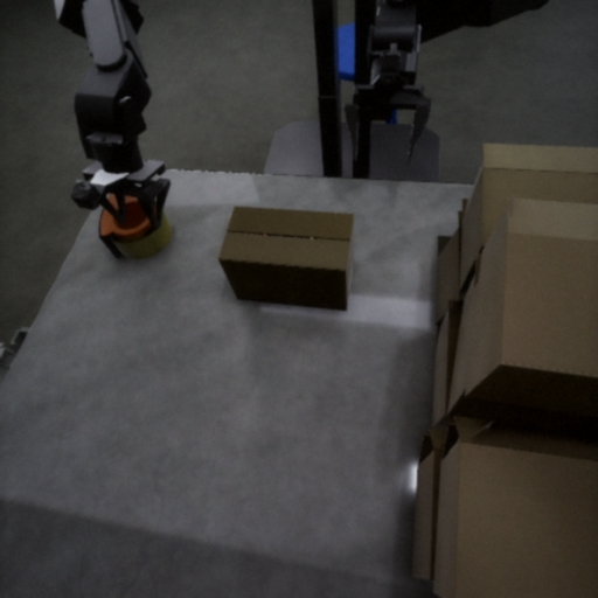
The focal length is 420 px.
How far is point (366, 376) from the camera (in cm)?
60.1
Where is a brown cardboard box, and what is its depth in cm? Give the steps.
Location: (311, 280)
Endpoints: (220, 249), (352, 262)
Span in pixels = √((352 - 220)² + (262 - 249)²) = 133 px
True span ≈ 18.4 cm
Distance = focal length × true span / span in pixels = 420 × 18.4 / 133 = 58.1 cm
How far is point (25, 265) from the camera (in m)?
1.742
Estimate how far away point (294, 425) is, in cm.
57.8
